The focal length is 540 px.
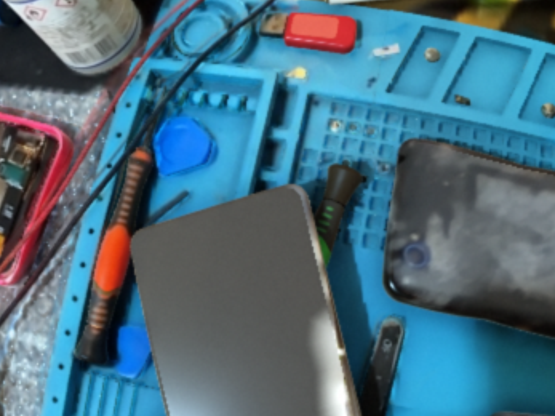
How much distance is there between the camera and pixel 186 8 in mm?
259

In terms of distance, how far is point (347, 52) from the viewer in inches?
9.44

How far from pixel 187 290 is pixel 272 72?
0.102 metres

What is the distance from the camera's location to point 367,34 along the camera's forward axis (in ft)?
0.802

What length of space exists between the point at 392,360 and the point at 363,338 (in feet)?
0.049

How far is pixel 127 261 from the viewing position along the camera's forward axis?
0.225m

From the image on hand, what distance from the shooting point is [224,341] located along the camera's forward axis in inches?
7.83

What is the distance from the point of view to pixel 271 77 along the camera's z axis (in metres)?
0.237

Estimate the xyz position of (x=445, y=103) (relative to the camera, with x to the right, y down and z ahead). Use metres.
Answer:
(0.075, -0.048, 0.234)

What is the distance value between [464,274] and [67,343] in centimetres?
16.8

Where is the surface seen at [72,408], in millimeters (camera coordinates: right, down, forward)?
(-92, 87, 218)

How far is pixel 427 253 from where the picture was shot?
206 mm

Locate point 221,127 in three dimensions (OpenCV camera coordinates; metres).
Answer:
(-0.025, -0.037, 0.244)

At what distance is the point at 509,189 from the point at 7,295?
0.231m

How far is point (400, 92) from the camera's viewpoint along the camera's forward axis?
23.8cm

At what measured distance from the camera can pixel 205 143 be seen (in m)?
0.240
